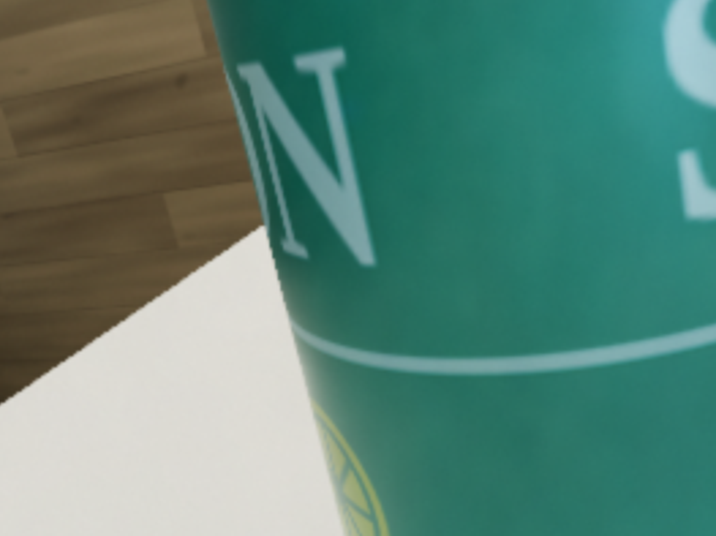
Operator: Judging from the image, how far is point (379, 34) from point (344, 365)?
[1] 0.12 m
[2] 0.06 m
[3] 0.25 m
[4] 0.03 m
Robot: [4]
Operator: Tell me how far into the scene point (344, 365) sits, measured from the camera.
[1] 0.08 m
[2] 0.04 m
[3] 0.02 m
Robot: [1]
Operator: how far away is point (581, 85) from the camera in this shot
[1] 0.06 m
[2] 0.03 m
Robot: [1]
Operator: How far back from the lens is point (564, 453)?
[1] 0.02 m
[2] 0.07 m
[3] 0.04 m
Robot: [2]
Operator: Can you estimate how far point (581, 85) is from point (464, 420)?
[1] 0.06 m
[2] 0.03 m
[3] 0.12 m
Robot: [2]
Operator: What's the depth to point (597, 311)?
[1] 0.01 m
[2] 0.02 m
[3] 0.07 m
[4] 0.03 m
Robot: [3]
Operator: How far does point (379, 34) lie from the point of view of this shot?
[1] 0.04 m
[2] 0.06 m
[3] 0.02 m
Robot: [2]
